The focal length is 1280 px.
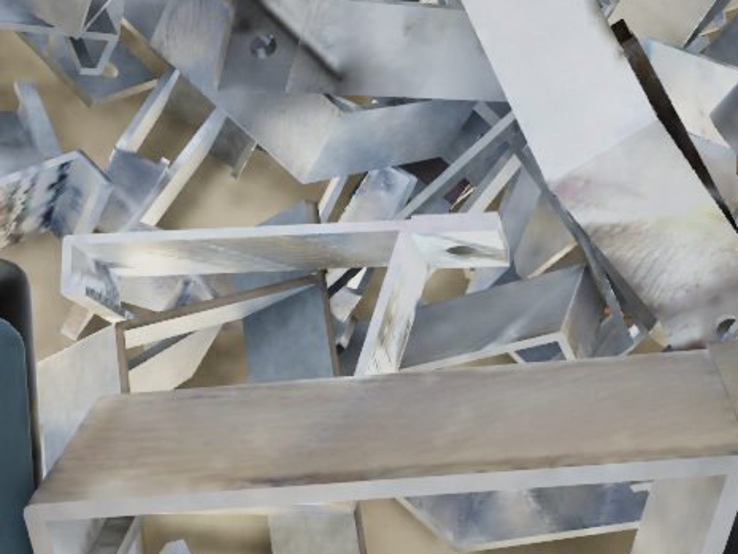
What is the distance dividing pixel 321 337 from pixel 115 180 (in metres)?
0.055

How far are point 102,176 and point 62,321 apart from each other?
25 mm

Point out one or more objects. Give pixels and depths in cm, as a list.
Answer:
- bent metal clip [530, 435]: 9.3 cm

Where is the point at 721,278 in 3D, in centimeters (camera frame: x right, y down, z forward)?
(5.8, 0.0, 20.8)

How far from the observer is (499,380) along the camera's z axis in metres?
0.103

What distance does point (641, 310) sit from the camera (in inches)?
8.75

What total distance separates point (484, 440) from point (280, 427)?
1.7cm

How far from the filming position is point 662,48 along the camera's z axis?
0.950ft

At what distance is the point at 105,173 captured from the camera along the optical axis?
0.229m

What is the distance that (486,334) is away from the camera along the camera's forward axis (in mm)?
200

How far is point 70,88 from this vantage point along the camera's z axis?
26.0cm

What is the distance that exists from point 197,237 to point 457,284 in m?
0.099

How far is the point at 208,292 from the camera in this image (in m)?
0.213

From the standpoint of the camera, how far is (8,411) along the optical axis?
0.301 feet

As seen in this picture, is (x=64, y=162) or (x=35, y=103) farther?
(x=35, y=103)

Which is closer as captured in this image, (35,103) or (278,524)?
(278,524)

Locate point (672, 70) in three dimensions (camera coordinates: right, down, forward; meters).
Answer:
(0.069, -0.047, 0.289)

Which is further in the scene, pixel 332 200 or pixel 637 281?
pixel 332 200
